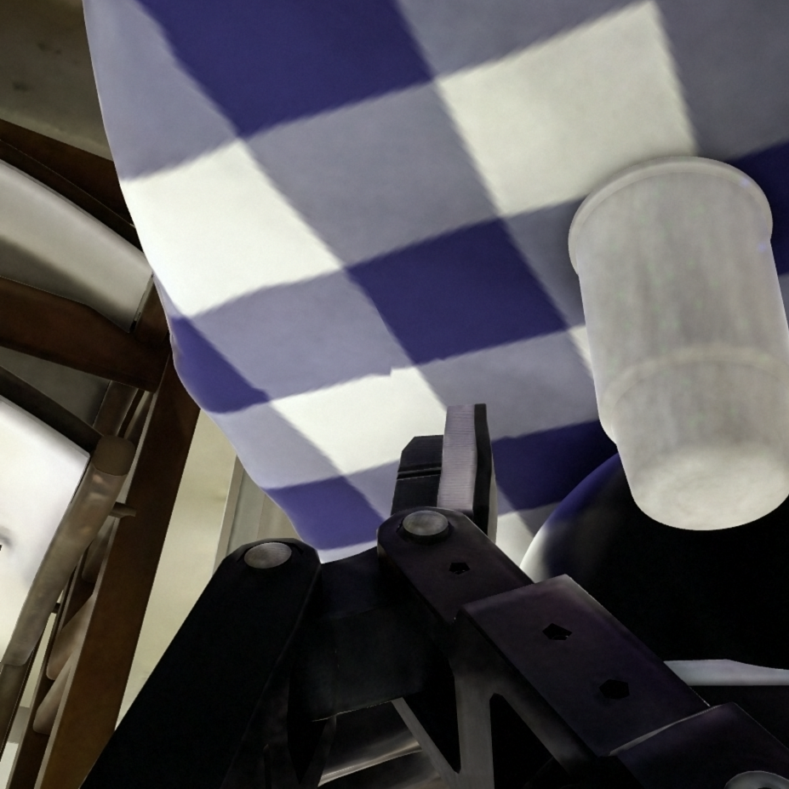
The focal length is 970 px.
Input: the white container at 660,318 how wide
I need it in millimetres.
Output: 38 millimetres
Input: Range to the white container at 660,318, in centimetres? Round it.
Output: 18 centimetres
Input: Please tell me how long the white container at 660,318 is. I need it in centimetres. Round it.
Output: 8 centimetres
